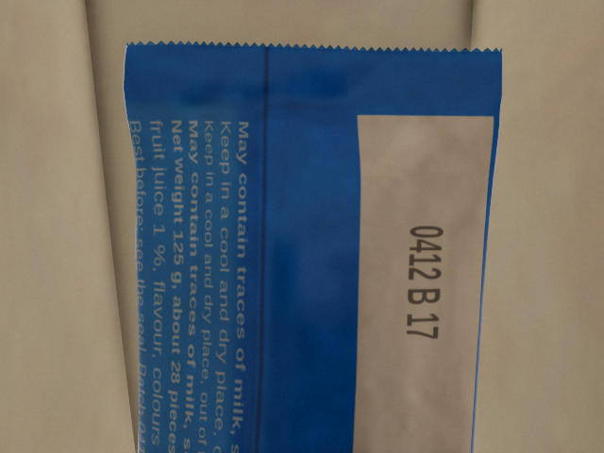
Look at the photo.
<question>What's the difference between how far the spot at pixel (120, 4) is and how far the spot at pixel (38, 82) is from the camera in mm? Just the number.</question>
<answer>37</answer>
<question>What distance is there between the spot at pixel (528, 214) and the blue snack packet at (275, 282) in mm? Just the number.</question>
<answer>87</answer>
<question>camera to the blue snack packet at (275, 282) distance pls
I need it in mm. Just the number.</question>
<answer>79</answer>
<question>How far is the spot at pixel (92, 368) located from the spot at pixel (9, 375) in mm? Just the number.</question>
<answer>51</answer>
